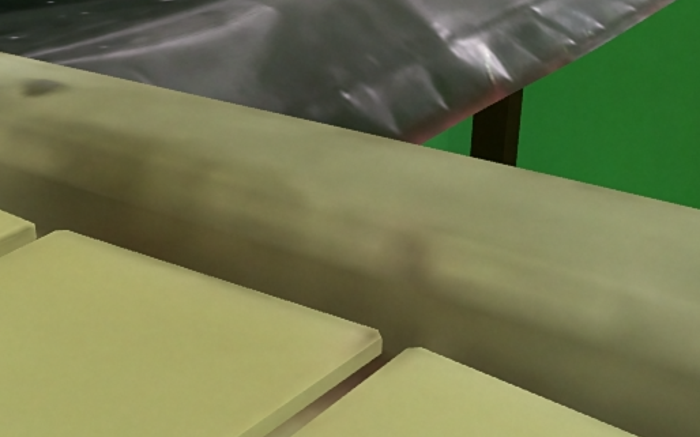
Depth estimate for the dough square at (100, 351), please. (in cm) Use a full sentence. The z-distance from the camera to the dough square at (100, 351) is 10.6 cm.
At what distance from the camera does the surface at (612, 244) appear (cm)? Use a full sentence. In this image, the depth of the surface at (612, 244) is roughly 11.2 cm.
Tell me which of the surface at (188, 229) and the surface at (217, 387) sits nearer to the lens. Use a full sentence. In this photo, of the surface at (188, 229) and the surface at (217, 387), the one closer to the camera is the surface at (217, 387).
distance from camera to the surface at (590, 400) (cm)? Use a full sentence. The surface at (590, 400) sits 10.5 cm from the camera.
In this picture, how far from the camera is the surface at (632, 405) (cm)? Use a full sentence. The estimated depth of the surface at (632, 405) from the camera is 10.3 cm.
Tell me the distance between the surface at (612, 244) and the dough square at (100, 351). (in cm) Use a full sentence. From the surface at (612, 244) to the dough square at (100, 351) it is 5.0 cm.
How far would I have to move to get from the surface at (188, 229) to the surface at (303, 238) in a straight line (cm)? Use a full sentence. The surface at (188, 229) and the surface at (303, 238) sit about 1.5 cm from each other.
